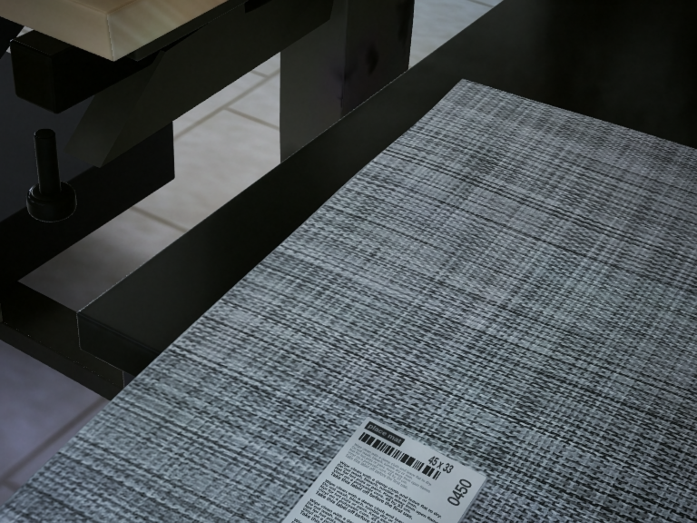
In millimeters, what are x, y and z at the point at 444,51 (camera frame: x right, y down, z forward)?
(48, -105, 640)

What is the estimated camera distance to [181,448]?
1.330 ft

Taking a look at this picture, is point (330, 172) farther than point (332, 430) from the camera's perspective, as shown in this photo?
Yes

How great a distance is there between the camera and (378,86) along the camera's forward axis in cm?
100.6

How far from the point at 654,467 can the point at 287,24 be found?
1.787 feet

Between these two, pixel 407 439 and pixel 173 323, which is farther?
pixel 173 323

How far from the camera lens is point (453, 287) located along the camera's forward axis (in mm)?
480

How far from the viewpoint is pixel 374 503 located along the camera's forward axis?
1.279 feet

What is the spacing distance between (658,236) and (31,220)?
1075 millimetres

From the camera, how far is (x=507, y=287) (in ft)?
1.583

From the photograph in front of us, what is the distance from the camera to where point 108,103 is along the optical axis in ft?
2.536

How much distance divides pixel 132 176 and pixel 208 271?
114.5 cm

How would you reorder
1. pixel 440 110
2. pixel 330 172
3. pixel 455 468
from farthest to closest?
pixel 440 110 → pixel 330 172 → pixel 455 468

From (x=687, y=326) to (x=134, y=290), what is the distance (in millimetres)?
203

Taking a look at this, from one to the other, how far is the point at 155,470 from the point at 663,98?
0.332m

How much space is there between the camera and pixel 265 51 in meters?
0.870

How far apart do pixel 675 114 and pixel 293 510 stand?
307 mm

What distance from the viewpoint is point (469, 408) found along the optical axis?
42.6 cm

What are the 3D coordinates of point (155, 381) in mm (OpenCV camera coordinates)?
(-64, 40, 430)

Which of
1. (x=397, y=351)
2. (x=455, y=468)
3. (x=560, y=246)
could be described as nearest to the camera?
(x=455, y=468)

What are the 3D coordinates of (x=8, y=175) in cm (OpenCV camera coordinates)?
(-39.9, -10.1, 151.1)

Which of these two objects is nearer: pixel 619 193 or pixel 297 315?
pixel 297 315

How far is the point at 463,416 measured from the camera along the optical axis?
423 mm
